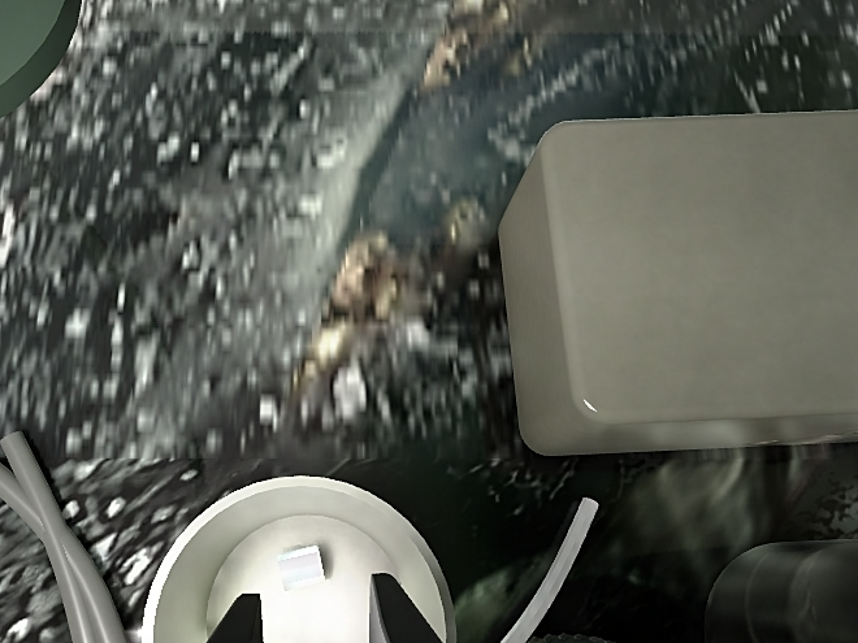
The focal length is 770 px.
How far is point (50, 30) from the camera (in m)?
0.236
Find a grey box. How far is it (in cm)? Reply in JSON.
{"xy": [640, 263], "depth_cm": 17.4}
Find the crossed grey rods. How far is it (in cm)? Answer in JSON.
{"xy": [87, 615], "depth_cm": 19.2}
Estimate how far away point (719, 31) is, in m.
0.252
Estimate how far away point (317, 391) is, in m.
0.217
